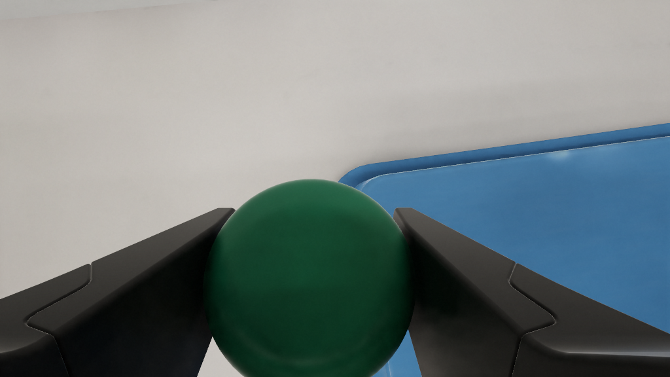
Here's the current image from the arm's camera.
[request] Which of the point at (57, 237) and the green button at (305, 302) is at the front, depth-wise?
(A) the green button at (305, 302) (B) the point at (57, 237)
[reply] (A)
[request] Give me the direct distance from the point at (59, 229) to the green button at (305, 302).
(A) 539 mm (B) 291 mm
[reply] (B)
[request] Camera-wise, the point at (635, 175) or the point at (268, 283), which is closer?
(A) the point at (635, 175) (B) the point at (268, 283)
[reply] (B)
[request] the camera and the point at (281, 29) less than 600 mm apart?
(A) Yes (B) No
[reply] (A)
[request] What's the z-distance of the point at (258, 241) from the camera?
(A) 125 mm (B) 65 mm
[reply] (B)
